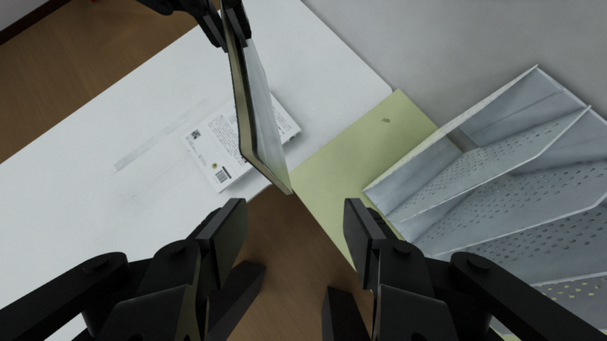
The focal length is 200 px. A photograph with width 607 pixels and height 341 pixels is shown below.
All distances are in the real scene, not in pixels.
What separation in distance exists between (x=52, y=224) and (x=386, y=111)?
959 millimetres

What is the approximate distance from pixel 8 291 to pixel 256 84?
0.89 metres

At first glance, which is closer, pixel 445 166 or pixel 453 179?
pixel 453 179

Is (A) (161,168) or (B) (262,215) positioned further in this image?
(B) (262,215)

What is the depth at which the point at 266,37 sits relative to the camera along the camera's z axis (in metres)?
0.61

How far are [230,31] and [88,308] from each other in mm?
187

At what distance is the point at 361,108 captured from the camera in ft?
1.80

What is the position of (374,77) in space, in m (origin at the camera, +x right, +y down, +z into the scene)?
(0.200, -0.262, 0.562)

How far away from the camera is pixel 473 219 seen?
1.244 ft

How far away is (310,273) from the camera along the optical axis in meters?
1.13

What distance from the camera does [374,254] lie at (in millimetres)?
66

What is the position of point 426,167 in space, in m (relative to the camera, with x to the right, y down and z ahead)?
(0.301, -0.008, 0.487)

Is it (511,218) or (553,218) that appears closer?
(553,218)

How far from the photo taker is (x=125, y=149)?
1.884ft

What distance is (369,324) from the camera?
3.488 feet

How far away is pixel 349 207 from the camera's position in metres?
0.09

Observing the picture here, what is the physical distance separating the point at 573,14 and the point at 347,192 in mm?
410

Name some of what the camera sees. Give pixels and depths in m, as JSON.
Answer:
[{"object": "thin book", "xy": [261, 148], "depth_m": 0.141}]
